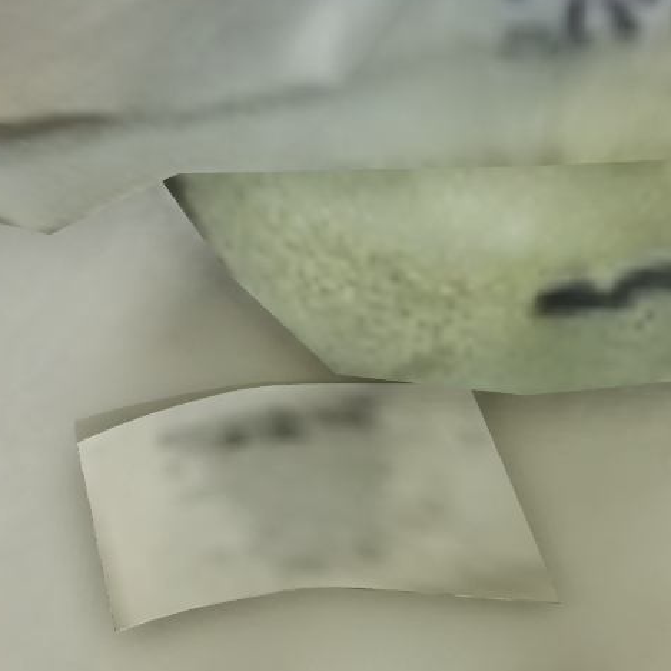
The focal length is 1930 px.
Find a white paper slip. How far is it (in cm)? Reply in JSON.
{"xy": [371, 514], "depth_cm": 25.7}
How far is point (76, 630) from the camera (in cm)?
26.1
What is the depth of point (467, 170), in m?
0.234
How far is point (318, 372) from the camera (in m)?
0.270
